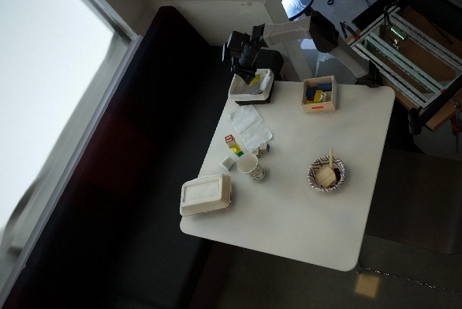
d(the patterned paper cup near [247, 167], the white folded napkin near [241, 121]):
0.3 m
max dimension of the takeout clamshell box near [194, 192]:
0.2 m
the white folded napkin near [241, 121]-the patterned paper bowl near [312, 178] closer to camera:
The patterned paper bowl
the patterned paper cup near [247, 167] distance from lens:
1.7 m
